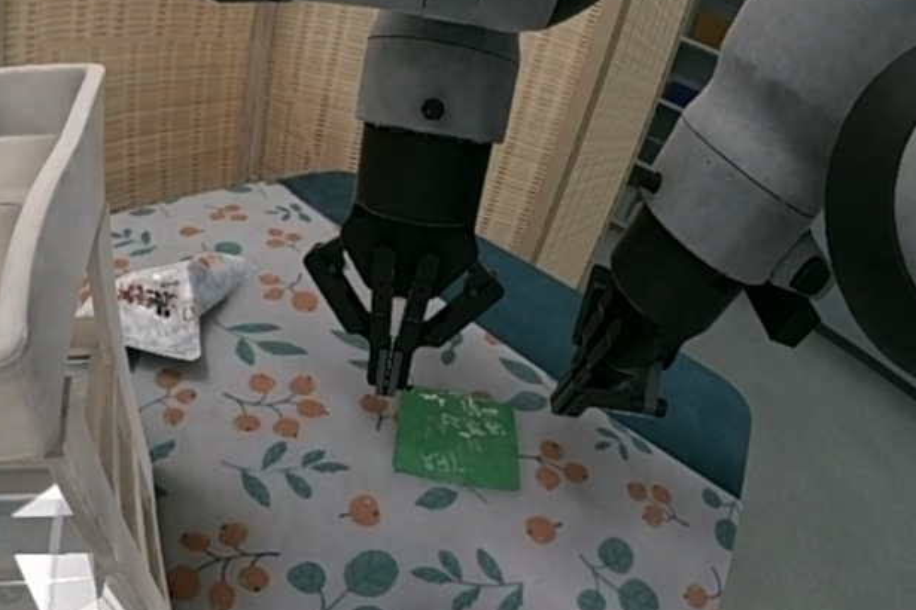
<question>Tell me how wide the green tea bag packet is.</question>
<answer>~95 millimeters</answer>
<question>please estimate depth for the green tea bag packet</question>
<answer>~363 millimeters</answer>
